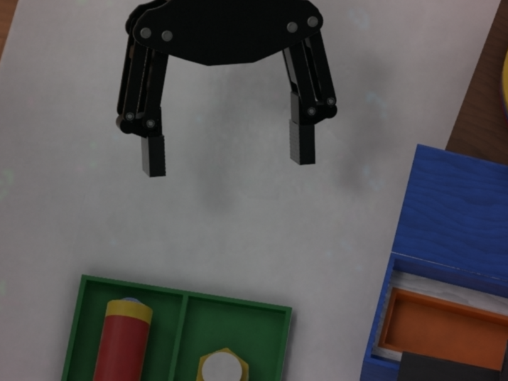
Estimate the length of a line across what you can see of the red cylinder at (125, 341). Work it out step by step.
Actual size ≈ 2.3 cm
Edges: (101, 337), (146, 345)
Size in pixels = √((146 − 101)² + (345 − 337)²) = 46 px
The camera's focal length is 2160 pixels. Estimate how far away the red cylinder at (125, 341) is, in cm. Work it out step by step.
Depth = focal length × actual size ÷ size in pixels = 2160 × 2.3 ÷ 46 = 108.0 cm
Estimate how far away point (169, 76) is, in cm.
114.1
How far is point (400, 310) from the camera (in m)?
1.02
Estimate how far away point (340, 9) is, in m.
1.15
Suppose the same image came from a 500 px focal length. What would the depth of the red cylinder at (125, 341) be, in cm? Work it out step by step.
Depth = focal length × actual size ÷ size in pixels = 500 × 2.3 ÷ 46 = 25.0 cm
